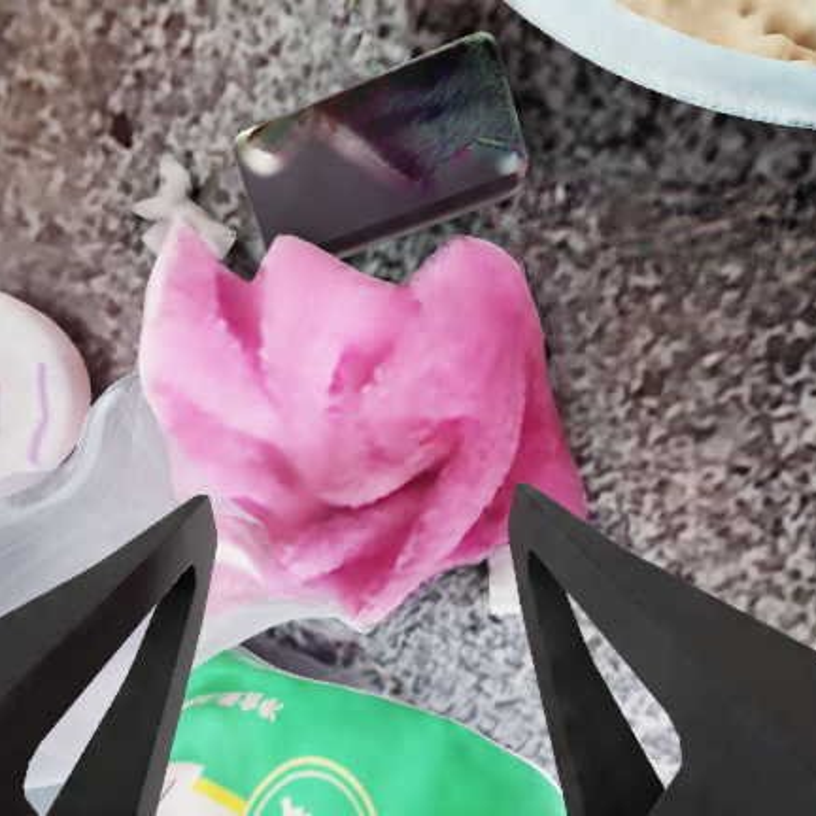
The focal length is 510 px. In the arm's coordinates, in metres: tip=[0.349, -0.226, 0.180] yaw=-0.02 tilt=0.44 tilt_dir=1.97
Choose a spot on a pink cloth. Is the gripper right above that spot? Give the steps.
Pink cloth: pixel (408, 439)
Spot straight below the gripper: (407, 433)
Error right in the picture ≈ 0.000 m
Error up in the picture ≈ -0.002 m
Picture right, in the arm's axes = (cos(yaw), sin(yaw)) = (cos(-0.02), sin(-0.02)) = (1.000, -0.020)
Picture up, in the arm's axes = (-sin(yaw), cos(yaw)) = (0.020, 1.000)
Move = error right * picture right + error up * picture up = 0.000 * (1.000, -0.020) + (-0.002) * (0.020, 1.000) = (0.000, -0.002) m
New position = tip + move = (0.349, -0.226) + (0.000, -0.002) = (0.349, -0.228) m
Distance to move = sqrt(0.000^2 + (-0.002)^2) = 0.002 m
Lined up (within 0.02 m)? 0.002 < 0.02, so yes
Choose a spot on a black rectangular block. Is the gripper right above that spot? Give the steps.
Black rectangular block: pixel (414, 138)
Spot straight below the gripper: (407, 433)
Error right in the picture ≈ 0.000 m
Error up in the picture ≈ 0.111 m
Picture right, in the arm's axes = (cos(yaw), sin(yaw)) = (cos(-0.02), sin(-0.02)) = (1.000, -0.020)
Picture up, in the arm's axes = (-sin(yaw), cos(yaw)) = (0.020, 1.000)
Move = error right * picture right + error up * picture up = 0.000 * (1.000, -0.020) + 0.111 * (0.020, 1.000) = (0.002, 0.111) m
New position = tip + move = (0.349, -0.226) + (0.002, 0.111) = (0.351, -0.115) m
Distance to move = sqrt(0.002^2 + 0.111^2) = 0.111 m
Lined up (within 0.02 m)? 0.111 >= 0.02, so no
